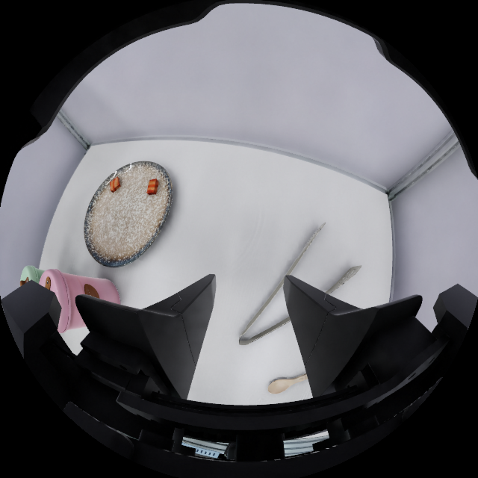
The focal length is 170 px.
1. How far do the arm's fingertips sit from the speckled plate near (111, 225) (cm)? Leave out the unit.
38.7
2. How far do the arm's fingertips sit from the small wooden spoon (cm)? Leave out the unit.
30.1
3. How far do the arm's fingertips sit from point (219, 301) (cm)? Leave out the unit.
21.1
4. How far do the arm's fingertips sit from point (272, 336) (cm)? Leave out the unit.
23.3
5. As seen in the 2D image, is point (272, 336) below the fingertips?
yes
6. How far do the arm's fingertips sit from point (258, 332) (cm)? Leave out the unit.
22.5
